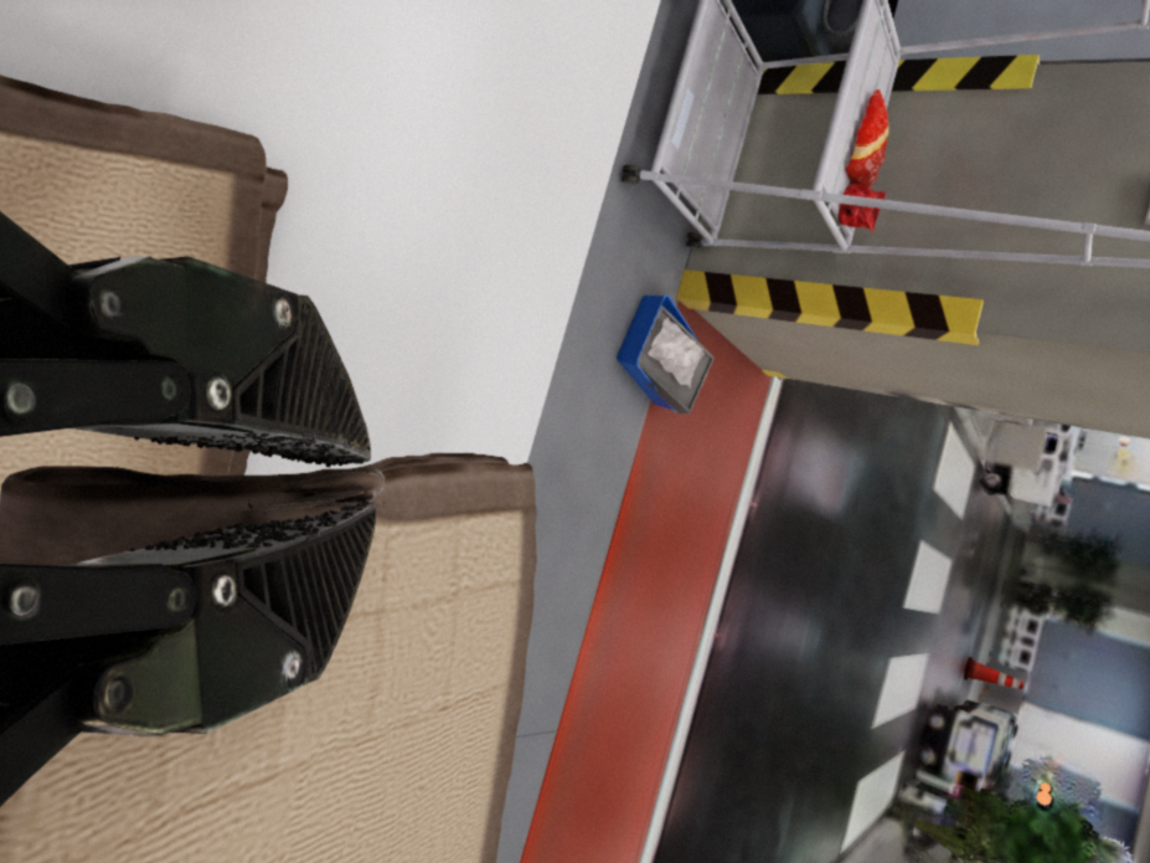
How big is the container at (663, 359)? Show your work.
Real size ≈ 23.7 cm
Edge pixels: (647, 397), (683, 316)
Size in the image = √((683 - 647)² + (397 - 316)²) = 89 px
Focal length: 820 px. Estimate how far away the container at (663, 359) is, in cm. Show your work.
Distance = focal length × real size / size in the image = 820 × 23.7 / 89 = 218.4 cm
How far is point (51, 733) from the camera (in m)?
0.099
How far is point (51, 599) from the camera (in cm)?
9.5
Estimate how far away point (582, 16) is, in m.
0.510
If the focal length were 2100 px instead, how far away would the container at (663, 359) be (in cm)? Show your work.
Distance = focal length × real size / size in the image = 2100 × 23.7 / 89 = 559.2 cm
